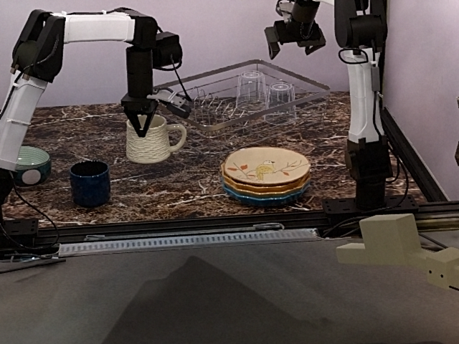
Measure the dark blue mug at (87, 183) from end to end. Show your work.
Real size ≈ 8.7 cm
Endpoints: (70, 185), (110, 181)
Size in the image = √((110 − 70)² + (185 − 181)²) = 40 px
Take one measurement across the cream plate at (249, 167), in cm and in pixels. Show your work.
Real size ≈ 19.3 cm
Endpoints: (223, 166), (310, 166)
Size in the image = 310 − 223 = 87 px
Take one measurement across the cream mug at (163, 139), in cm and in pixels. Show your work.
Real size ≈ 13.4 cm
Endpoints: (127, 139), (185, 139)
Size in the image = 185 − 127 = 58 px
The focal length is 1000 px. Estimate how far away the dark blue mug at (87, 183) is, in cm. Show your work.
Distance = focal length × real size / size in the image = 1000 × 8.7 / 40 = 217.5 cm
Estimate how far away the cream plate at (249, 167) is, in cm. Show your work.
Distance = focal length × real size / size in the image = 1000 × 19.3 / 87 = 221.8 cm
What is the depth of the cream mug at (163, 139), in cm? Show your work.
Distance = focal length × real size / size in the image = 1000 × 13.4 / 58 = 231.0 cm
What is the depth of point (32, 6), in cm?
268.2
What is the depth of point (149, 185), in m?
2.300
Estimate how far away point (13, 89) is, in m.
2.000
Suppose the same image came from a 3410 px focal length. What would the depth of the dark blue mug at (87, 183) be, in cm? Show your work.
Distance = focal length × real size / size in the image = 3410 × 8.7 / 40 = 741.7 cm
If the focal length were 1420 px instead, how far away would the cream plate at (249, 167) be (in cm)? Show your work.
Distance = focal length × real size / size in the image = 1420 × 19.3 / 87 = 315.0 cm
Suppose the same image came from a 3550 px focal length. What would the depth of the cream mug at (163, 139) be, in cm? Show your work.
Distance = focal length × real size / size in the image = 3550 × 13.4 / 58 = 820.2 cm
